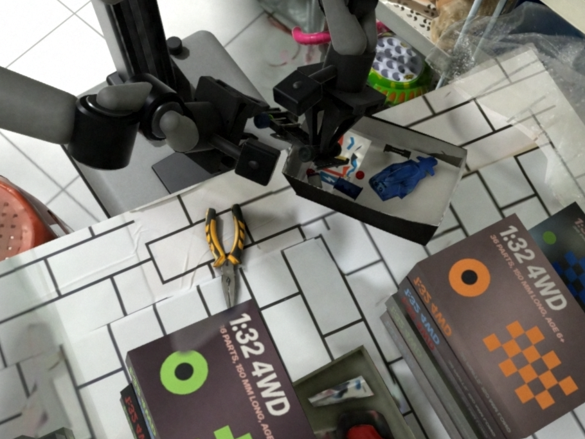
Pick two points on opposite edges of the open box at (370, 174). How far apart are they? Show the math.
Physical size ≈ 15.5 cm
Edge pixels: (354, 218), (391, 122)
Size in the image = √((391 − 354)² + (218 − 122)²) = 103 px
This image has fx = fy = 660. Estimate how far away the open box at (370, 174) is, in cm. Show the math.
Depth = focal length × physical size ÷ size in the image = 660 × 15.5 ÷ 103 = 99.3 cm
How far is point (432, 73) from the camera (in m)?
1.480
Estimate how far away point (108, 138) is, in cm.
64.5
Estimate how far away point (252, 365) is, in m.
0.645
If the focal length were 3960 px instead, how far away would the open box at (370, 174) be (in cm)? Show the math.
Depth = focal length × physical size ÷ size in the image = 3960 × 15.5 ÷ 103 = 595.9 cm
